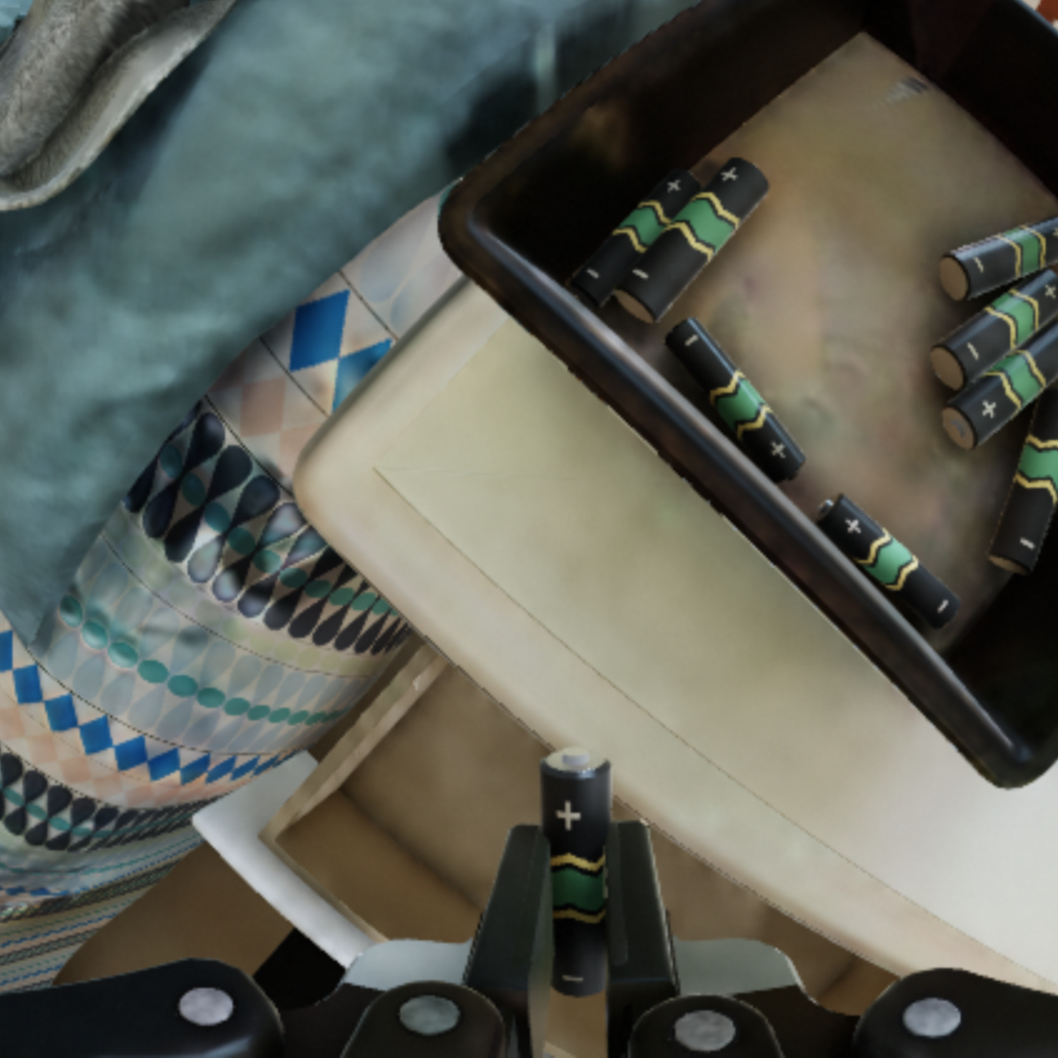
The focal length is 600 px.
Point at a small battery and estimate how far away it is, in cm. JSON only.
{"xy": [724, 378], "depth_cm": 12.9}
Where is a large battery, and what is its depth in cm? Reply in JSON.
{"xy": [954, 361], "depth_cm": 12.4}
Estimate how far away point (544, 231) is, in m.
0.124
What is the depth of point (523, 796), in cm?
29.5
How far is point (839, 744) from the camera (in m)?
0.150
